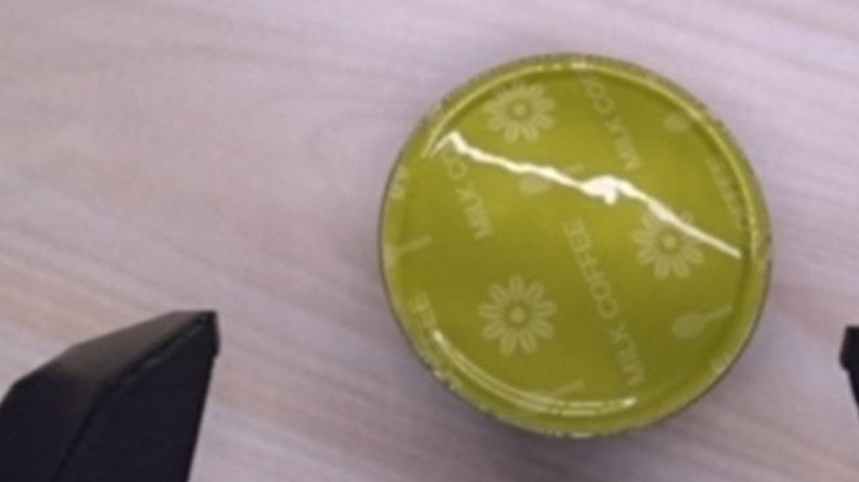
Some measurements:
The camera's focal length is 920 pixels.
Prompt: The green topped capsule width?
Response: Around 5.3 cm

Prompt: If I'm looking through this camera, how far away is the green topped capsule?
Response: Around 12.1 cm

